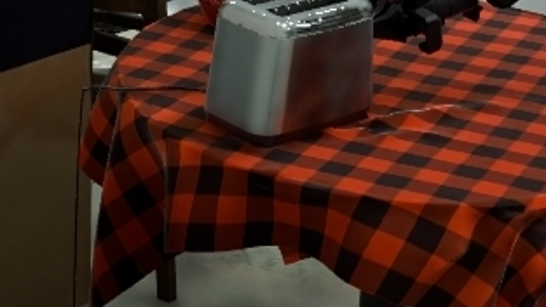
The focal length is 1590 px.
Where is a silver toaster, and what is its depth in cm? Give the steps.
Location: (274, 42)
Edges: (211, 63), (373, 63)
Size in pixels = 373 - 211 = 162 px
Actual size ≈ 24.2 cm
Distance from the camera = focal length · actual size / size in pixels = 1590 · 24.2 / 162 = 237.5 cm
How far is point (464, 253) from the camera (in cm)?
213.7
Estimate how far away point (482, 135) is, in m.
2.35
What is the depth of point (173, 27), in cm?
271.5
